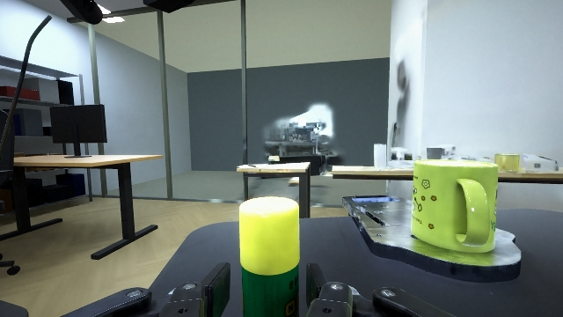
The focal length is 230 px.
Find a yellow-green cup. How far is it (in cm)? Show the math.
Position in the image: (452, 209)
Edge pixels: (452, 250), (456, 160)
Span in pixels = sqrt((456 - 452)^2 + (250 - 160)^2) = 90 px
True span: about 11.0 cm
Distance from the camera = focal length * true span / span in pixels = 230 * 11.0 / 90 = 28.1 cm
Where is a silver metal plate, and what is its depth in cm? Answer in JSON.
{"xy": [375, 223], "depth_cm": 35.0}
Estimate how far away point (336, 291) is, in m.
0.090
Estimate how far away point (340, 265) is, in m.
0.269
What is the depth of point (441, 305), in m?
0.204
